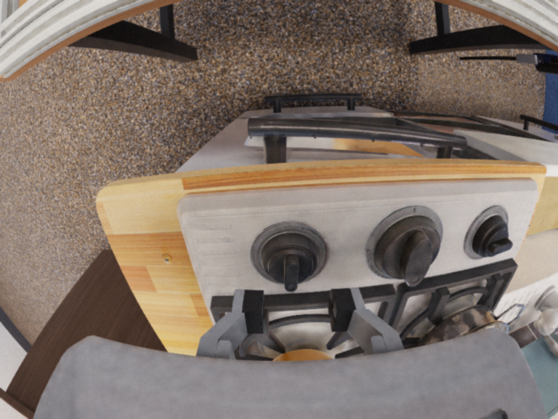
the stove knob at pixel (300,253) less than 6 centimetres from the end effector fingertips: Yep
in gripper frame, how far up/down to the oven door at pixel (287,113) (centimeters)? up: 4.6
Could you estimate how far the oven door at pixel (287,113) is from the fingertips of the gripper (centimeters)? 40.6
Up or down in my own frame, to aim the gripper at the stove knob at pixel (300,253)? up
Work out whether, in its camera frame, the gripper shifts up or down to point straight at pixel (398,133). up
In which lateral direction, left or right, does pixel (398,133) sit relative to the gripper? right
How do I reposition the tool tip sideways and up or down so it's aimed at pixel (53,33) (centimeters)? left: 14.5, up: 15.6
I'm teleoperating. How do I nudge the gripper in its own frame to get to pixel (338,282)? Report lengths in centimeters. right: 3.2, down: 2.3, forward: 3.3
